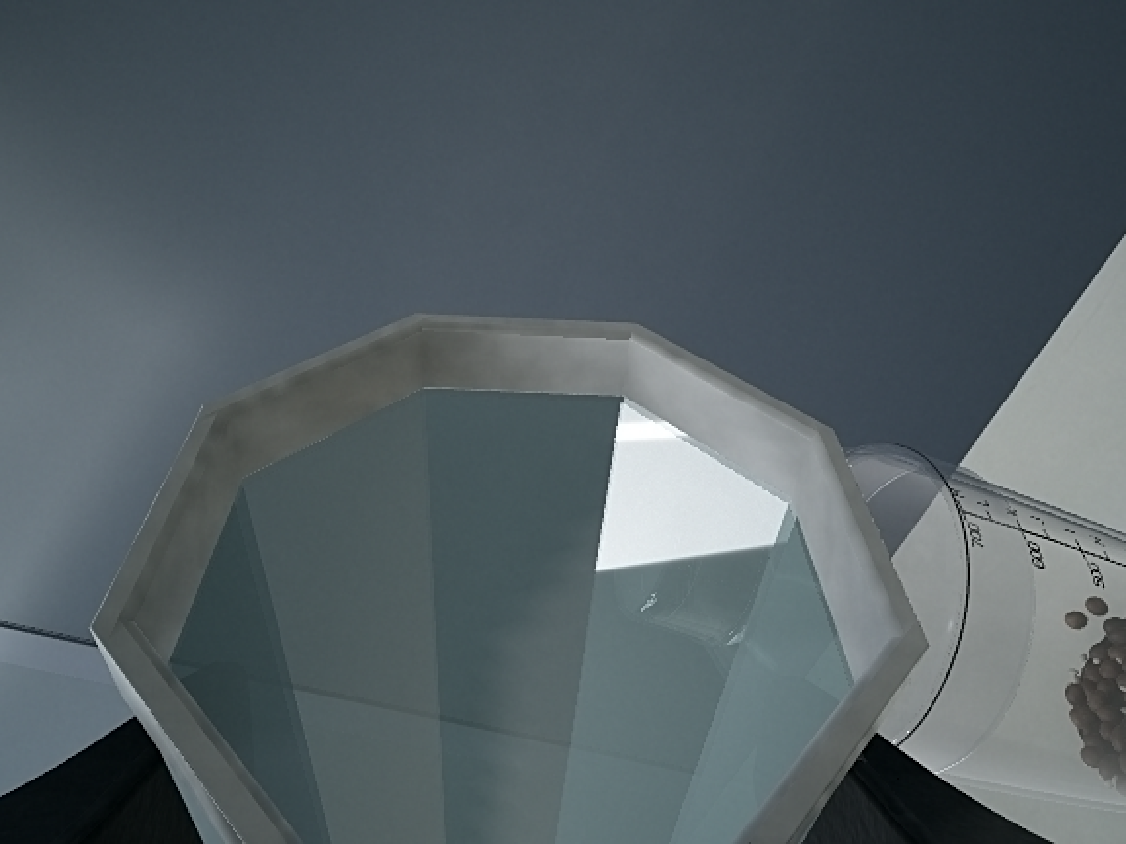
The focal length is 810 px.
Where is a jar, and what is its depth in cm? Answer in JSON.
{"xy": [458, 663], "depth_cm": 16.7}
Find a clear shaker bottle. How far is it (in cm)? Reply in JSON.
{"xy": [1109, 721], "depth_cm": 20.3}
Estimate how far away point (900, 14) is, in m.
0.658
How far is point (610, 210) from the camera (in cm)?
75.4
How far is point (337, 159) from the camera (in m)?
0.724
